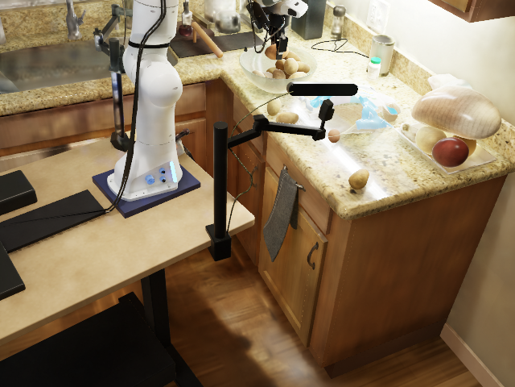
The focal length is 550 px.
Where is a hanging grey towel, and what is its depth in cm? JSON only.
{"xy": [273, 240], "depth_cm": 193.1}
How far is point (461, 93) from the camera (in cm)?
169.8
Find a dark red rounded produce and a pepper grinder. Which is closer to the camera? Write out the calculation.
Dark red rounded produce: at (450, 148), depth ≈ 162.9 cm
Pepper grinder: at (335, 30), depth ≈ 240.0 cm
Depths: 162.9 < 240.0
Answer: dark red rounded produce
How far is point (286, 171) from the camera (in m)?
1.833
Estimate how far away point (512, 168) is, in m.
1.753
